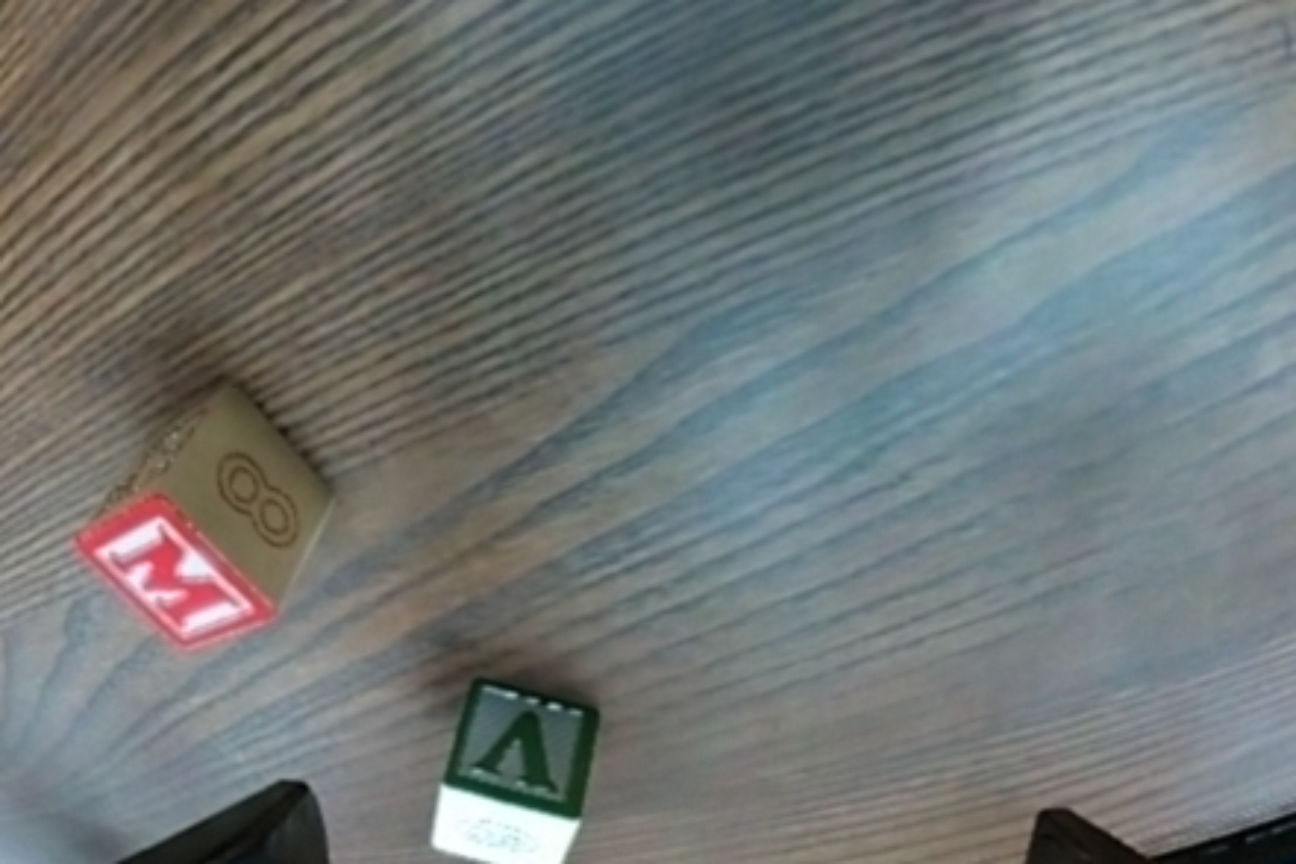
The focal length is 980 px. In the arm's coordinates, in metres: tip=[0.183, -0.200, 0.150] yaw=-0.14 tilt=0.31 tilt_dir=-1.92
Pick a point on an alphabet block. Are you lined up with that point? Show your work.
Alphabet block: pixel (204, 492)
Spot straight below the gripper: (717, 416)
Gap right in the picture ≈ -0.080 m
Gap up in the picture ≈ -0.004 m
Picture right, in the arm's axes = (cos(yaw), sin(yaw)) = (cos(-0.14), sin(-0.14)) = (0.990, -0.140)
Picture up, in the arm's axes = (-sin(yaw), cos(yaw)) = (0.140, 0.990)
Move = gap right × picture right + gap up × picture up = -0.080 × (0.990, -0.140) + (-0.004) × (0.140, 0.990) = (-0.080, 0.007) m
New position = tip + move = (0.183, -0.200) + (-0.080, 0.007) = (0.103, -0.193) m
Distance to move = √((-0.080)² + 0.007²) = 0.080 m
Lined up (within 0.02 m)? 0.080 ≥ 0.02, so no
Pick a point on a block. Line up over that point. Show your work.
Block: pixel (530, 797)
Spot straight below the gripper: (717, 416)
Gap right in the picture ≈ -0.032 m
Gap up in the picture ≈ -0.078 m
Picture right, in the arm's axes = (cos(yaw), sin(yaw)) = (cos(-0.14), sin(-0.14)) = (0.990, -0.140)
Picture up, in the arm's axes = (-sin(yaw), cos(yaw)) = (0.140, 0.990)
Move = gap right × picture right + gap up × picture up = -0.032 × (0.990, -0.140) + (-0.078) × (0.140, 0.990) = (-0.043, -0.073) m
New position = tip + move = (0.183, -0.200) + (-0.043, -0.073) = (0.140, -0.273) m
Distance to move = √((-0.043)² + (-0.073)²) = 0.085 m
Already lined up (within 0.02 m)? 0.085 ≥ 0.02, so no
